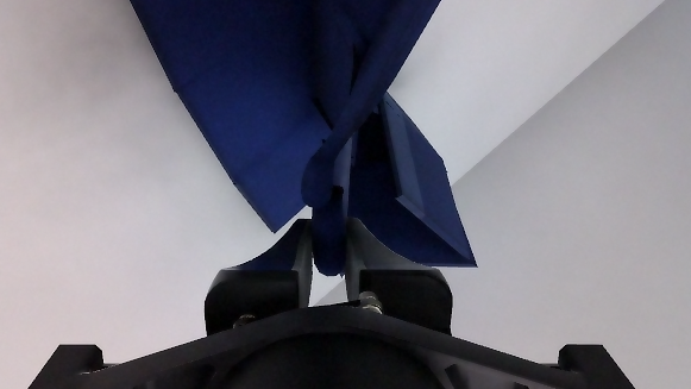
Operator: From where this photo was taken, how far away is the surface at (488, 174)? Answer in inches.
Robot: 25.8 inches
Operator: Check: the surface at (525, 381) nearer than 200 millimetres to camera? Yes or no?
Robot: yes
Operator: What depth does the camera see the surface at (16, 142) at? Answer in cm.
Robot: 18.4 centimetres
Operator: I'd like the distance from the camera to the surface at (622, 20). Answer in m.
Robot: 0.703 metres
